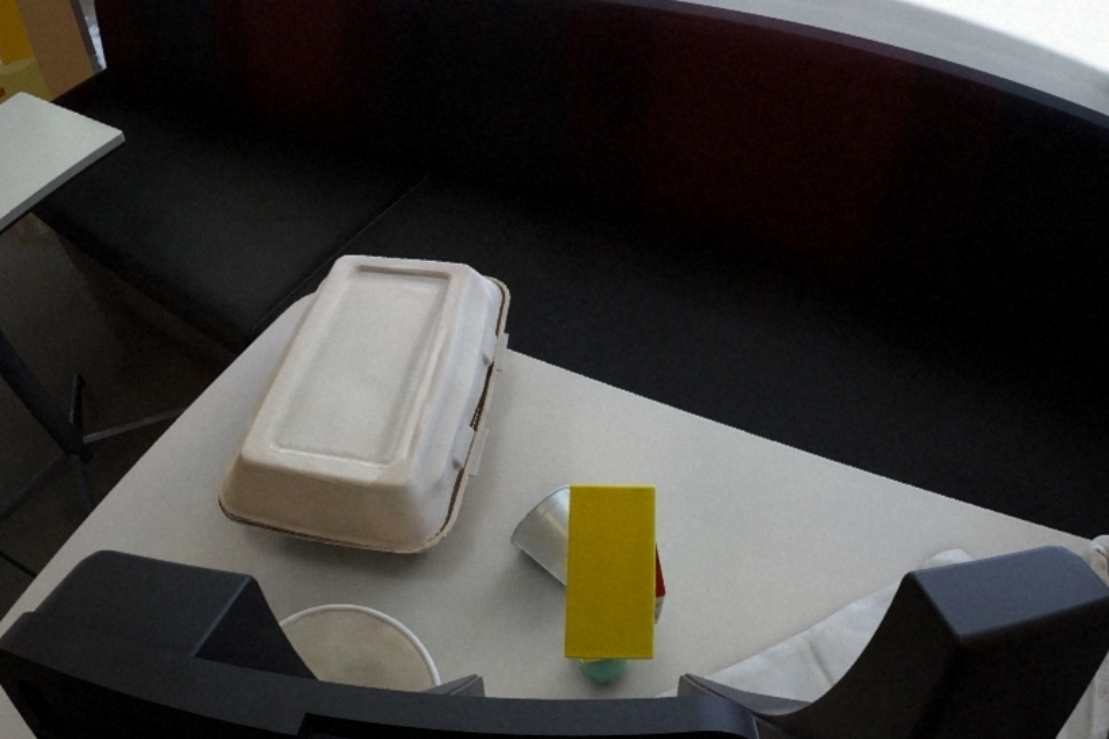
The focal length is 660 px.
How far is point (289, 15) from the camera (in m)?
1.165
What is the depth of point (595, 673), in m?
0.305
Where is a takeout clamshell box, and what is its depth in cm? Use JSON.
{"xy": [371, 423], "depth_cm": 36.2}
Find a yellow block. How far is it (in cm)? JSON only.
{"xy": [610, 527], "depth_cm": 21.1}
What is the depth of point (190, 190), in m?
1.225
